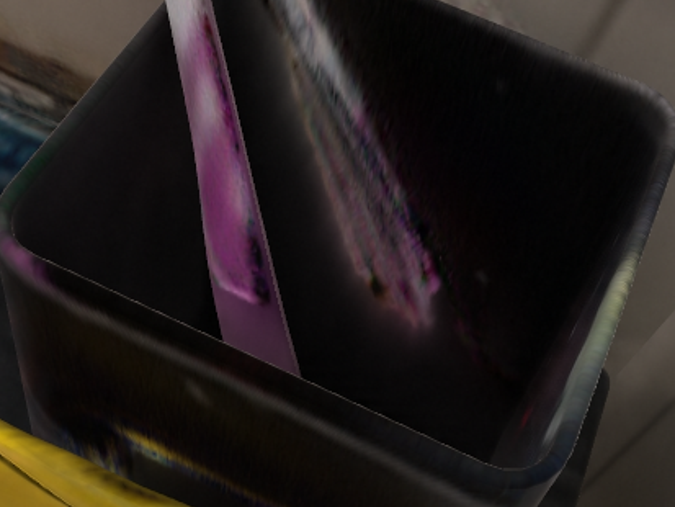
Question: what's the real distance point x=433, y=35 to point x=43, y=162
Answer: Approx. 6.6 cm.

Question: what's the real distance point x=327, y=218 to point x=443, y=370
Answer: Approx. 4.7 cm.

Question: what's the real distance point x=646, y=205 to point x=293, y=298
Answer: Approx. 10.8 cm.

Question: I'd like the distance from the camera to point x=646, y=205.
Answer: Approx. 15.3 cm.

Question: Quick one: depth of point x=327, y=218?
Answer: Approx. 21.9 cm.

Question: please estimate depth for point x=293, y=298
Answer: Approx. 24.5 cm.

